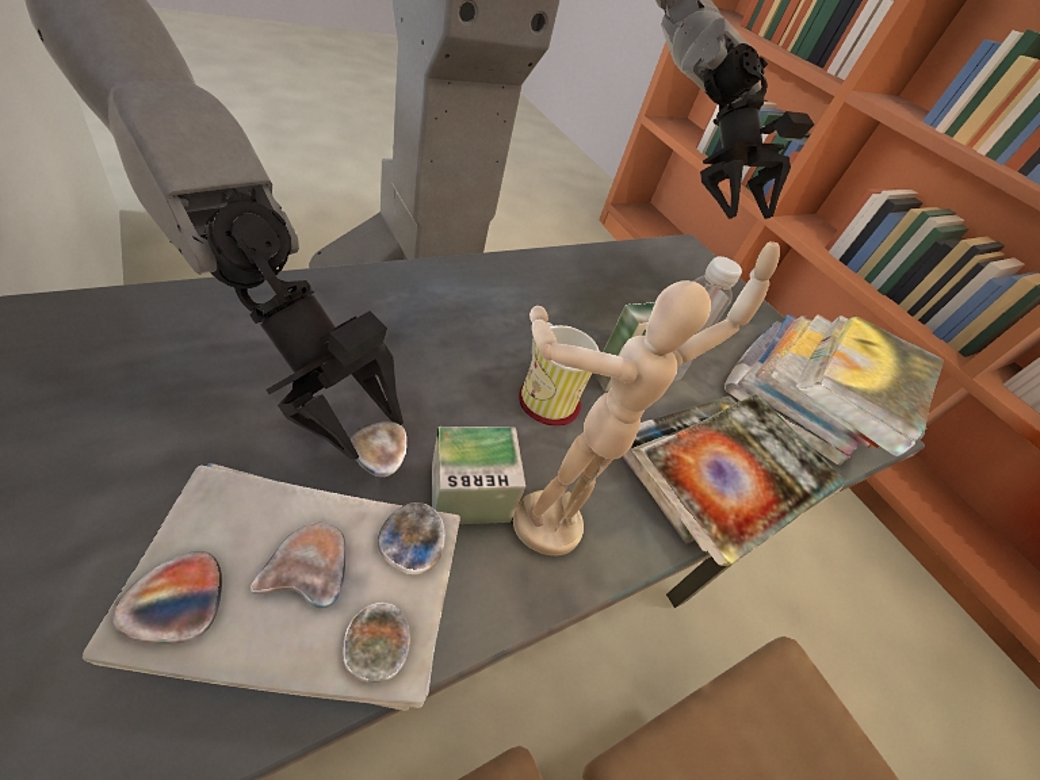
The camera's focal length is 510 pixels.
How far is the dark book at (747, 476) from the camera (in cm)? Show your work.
True size ≈ 15.5 cm
Edge pixels: (704, 419), (784, 526)
Size in the image = sqrt((784 - 704)^2 + (526 - 419)^2) = 134 px
Depth = focal length * true size / size in the image = 510 * 15.5 / 134 = 59.0 cm
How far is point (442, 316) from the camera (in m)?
0.762
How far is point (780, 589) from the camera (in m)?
1.449
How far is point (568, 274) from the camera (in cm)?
91.3
